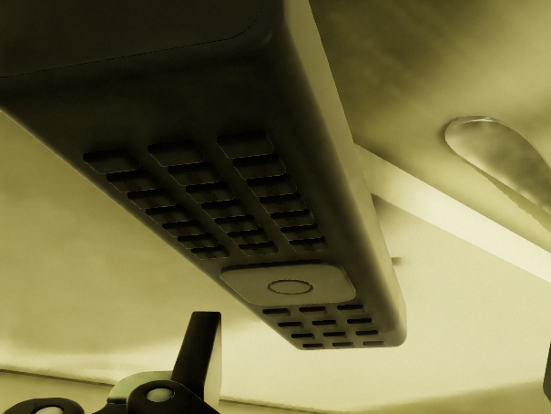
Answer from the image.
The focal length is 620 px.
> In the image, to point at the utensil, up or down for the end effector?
up
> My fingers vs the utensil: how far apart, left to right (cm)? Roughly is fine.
right by 3 cm
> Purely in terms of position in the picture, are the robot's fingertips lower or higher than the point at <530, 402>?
higher
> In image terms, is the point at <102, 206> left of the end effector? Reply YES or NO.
YES
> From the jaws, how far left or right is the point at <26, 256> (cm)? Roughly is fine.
left by 12 cm
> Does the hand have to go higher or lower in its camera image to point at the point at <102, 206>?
up
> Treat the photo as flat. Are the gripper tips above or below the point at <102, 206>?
below
